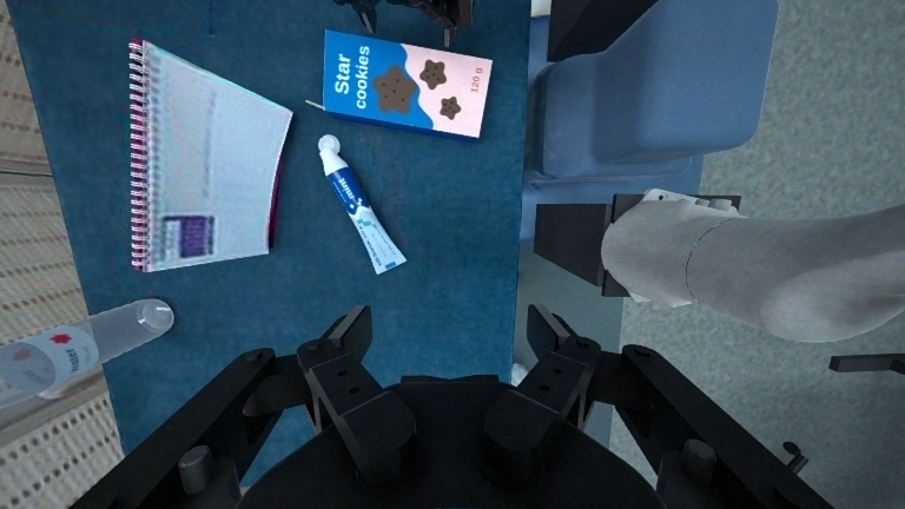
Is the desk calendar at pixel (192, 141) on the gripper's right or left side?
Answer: Left.
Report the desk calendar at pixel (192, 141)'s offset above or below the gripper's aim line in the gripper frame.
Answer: 12.4 centimeters up.
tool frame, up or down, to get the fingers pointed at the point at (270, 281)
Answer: Down.
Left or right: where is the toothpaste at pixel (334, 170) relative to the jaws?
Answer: Left.
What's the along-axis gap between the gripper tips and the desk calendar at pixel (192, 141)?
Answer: 16.2 centimeters.
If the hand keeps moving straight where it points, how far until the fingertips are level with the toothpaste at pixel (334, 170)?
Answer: 24.9 centimeters.
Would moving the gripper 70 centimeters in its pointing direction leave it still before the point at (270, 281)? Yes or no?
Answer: No.
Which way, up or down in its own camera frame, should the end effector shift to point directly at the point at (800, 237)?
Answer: Up.
